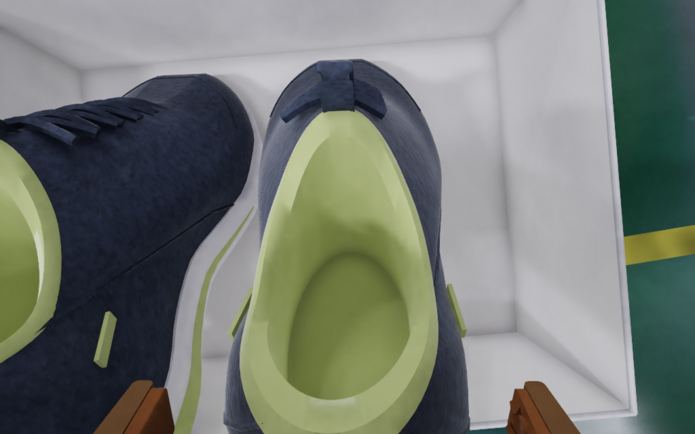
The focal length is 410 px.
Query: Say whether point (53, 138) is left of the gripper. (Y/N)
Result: Y
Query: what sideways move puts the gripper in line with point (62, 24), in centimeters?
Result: 15.8 cm to the left, roughly.
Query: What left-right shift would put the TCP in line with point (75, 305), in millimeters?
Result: From here, 85 mm to the left.
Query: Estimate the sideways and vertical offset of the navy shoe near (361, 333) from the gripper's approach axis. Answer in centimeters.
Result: Move 0.8 cm to the right and 3.3 cm down.
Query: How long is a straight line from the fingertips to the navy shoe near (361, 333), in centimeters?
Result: It measures 7.7 cm.
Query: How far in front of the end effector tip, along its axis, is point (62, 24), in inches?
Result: 7.3 in ahead.
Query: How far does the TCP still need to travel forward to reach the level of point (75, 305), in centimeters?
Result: Something like 4.5 cm.
